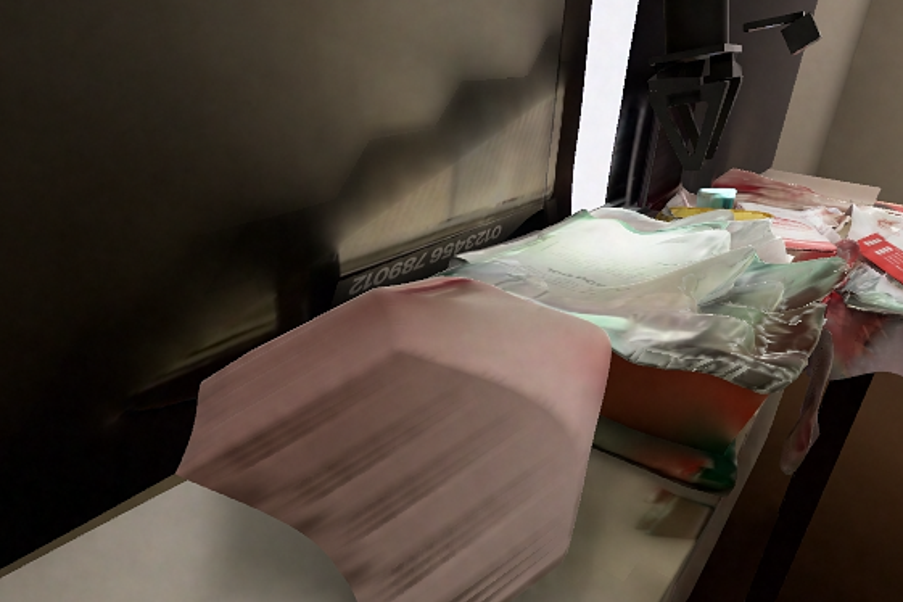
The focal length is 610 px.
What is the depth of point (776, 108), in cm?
132.3
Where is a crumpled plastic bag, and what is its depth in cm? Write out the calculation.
Pixel: (597, 287)
Edges: (496, 252), (820, 331)
Apparent size = sqrt((820 - 496)^2 + (331 - 252)^2) = 333 px
Actual size ≈ 24.5 cm
Distance from the camera = focal length * actual size / apparent size = 610 * 24.5 / 333 = 44.9 cm
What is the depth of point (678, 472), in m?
0.386
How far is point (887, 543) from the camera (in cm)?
142.6
